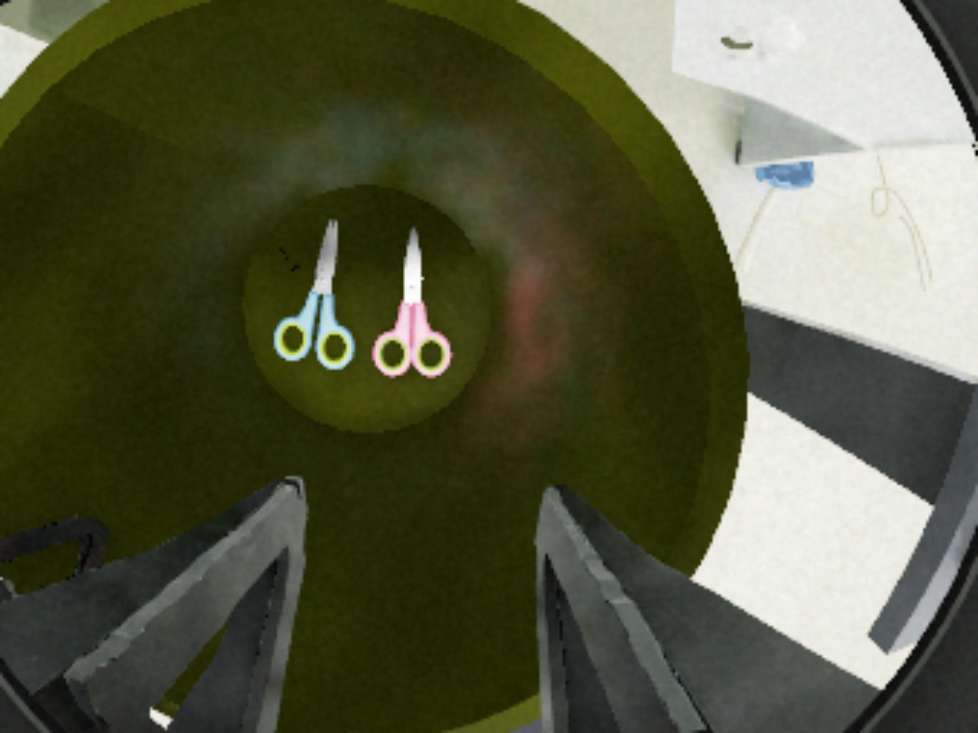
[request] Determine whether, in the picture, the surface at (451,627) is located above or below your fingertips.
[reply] below
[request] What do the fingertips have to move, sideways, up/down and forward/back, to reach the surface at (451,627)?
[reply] 0.4 inches right, 5.8 inches down, 2.7 inches forward
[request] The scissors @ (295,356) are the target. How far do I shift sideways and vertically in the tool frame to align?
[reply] 4.9 inches left, 4.9 inches down
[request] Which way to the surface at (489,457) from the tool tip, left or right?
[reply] right
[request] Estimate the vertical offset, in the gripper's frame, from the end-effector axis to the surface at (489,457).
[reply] 5.4 inches down
